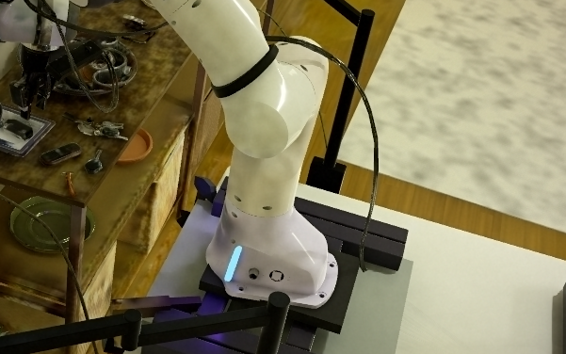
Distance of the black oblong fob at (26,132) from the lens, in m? 1.97
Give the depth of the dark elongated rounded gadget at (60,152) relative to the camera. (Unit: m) 1.95
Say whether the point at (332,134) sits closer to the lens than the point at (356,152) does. Yep
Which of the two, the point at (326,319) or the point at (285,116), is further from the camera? point at (326,319)
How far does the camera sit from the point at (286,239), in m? 1.49
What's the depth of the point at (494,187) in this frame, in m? 3.44
